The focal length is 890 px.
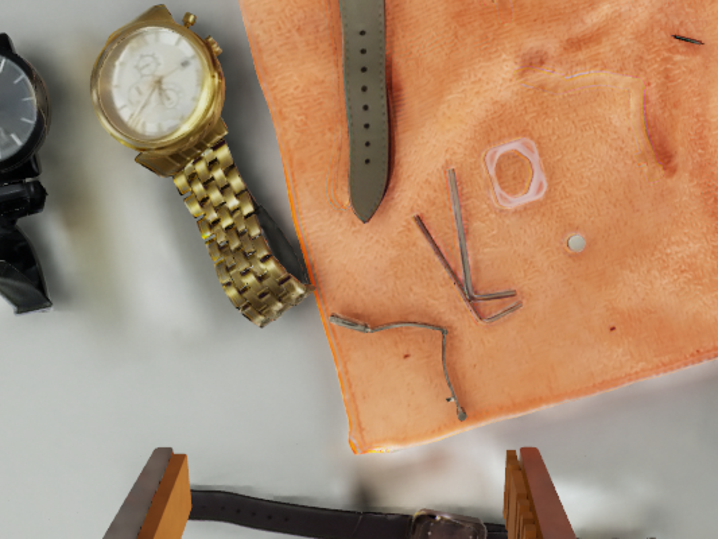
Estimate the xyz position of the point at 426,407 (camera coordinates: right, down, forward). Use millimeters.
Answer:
(26, 52, 337)

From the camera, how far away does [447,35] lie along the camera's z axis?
0.32m

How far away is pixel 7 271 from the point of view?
12.69 inches

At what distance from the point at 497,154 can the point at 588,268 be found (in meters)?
0.06

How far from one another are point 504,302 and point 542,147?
0.06 metres

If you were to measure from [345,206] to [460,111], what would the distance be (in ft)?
0.18

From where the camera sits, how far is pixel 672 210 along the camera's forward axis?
1.075ft

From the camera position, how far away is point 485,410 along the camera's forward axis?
0.34m

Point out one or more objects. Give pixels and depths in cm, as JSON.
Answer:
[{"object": "black watch", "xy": [20, 124], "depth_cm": 31.6}, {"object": "big gold watch", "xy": [183, 127], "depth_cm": 30.9}, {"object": "hex key", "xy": [455, 210], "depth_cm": 32.8}, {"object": "thin bent strip", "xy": [333, 317], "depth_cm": 32.7}, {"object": "leather strap watch", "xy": [365, 115], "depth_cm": 32.5}]

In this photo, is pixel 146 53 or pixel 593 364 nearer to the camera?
pixel 146 53

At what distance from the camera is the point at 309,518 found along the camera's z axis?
1.125 ft

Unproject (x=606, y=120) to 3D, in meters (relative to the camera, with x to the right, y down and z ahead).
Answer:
(0.091, -0.055, 0.325)

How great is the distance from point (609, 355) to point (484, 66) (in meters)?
0.12

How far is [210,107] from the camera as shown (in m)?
0.31

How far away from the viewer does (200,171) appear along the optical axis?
12.67 inches

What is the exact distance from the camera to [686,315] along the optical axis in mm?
333
